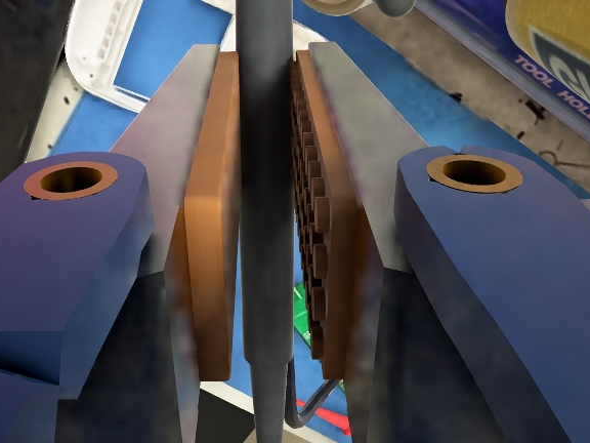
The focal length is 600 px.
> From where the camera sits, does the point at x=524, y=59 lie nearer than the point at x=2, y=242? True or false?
false
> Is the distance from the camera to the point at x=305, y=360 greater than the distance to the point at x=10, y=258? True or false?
true
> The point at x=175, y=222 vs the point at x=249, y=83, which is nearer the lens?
point at x=175, y=222
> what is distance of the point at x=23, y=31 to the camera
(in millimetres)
259
